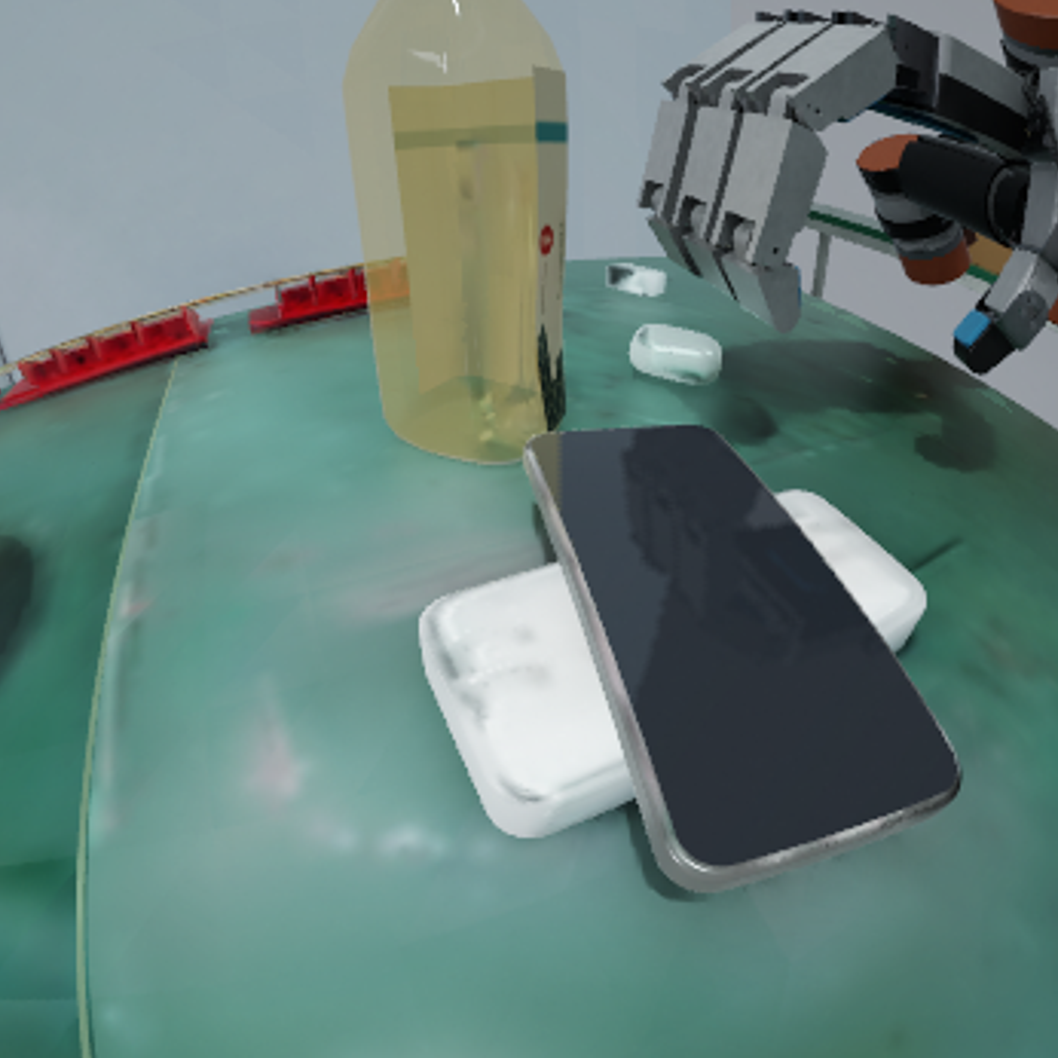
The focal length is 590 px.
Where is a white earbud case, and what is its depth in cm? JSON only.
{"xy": [686, 362], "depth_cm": 29.1}
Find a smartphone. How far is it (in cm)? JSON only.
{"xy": [747, 680], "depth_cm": 11.5}
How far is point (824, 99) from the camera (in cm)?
12.8
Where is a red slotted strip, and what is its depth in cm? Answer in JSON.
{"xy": [56, 368], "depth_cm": 39.3}
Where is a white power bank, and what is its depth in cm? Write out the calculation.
Location: (530, 704)
Endpoints: (451, 730), (599, 681)
Apparent span = sqrt((599 - 451)**2 + (730 - 681)**2) = 156 px
True span ~ 3.6 cm
Distance = focal length * true span / apparent span = 590 * 3.6 / 156 = 13.6 cm
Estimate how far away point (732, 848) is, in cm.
8.8
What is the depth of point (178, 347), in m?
0.41
